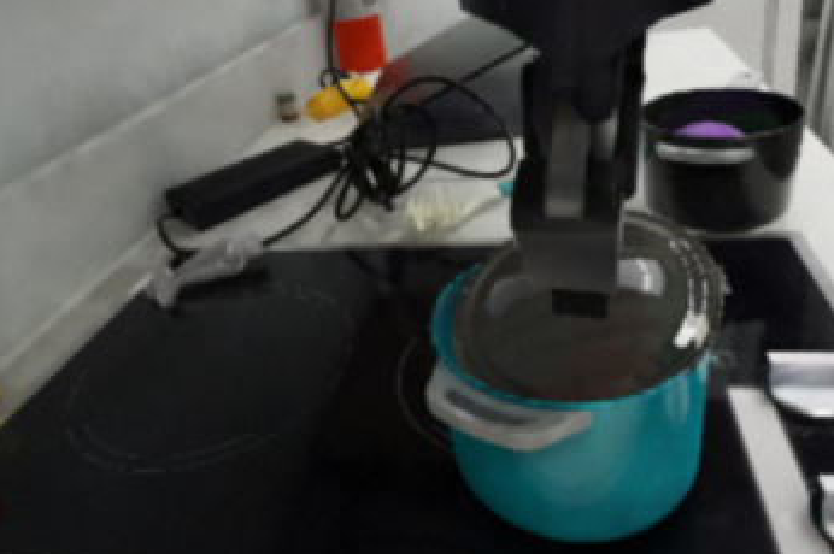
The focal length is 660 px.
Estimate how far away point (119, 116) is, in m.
0.616
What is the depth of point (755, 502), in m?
0.272
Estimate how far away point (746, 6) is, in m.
1.095
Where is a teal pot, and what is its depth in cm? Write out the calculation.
Position in the image: (618, 478)
Edges: (433, 371), (696, 467)
Size in the image = sqrt((696 - 433)**2 + (467 - 371)**2) = 280 px
True size ~ 11.1 cm
Depth = focal length * true size / size in the image = 660 * 11.1 / 280 = 26.2 cm
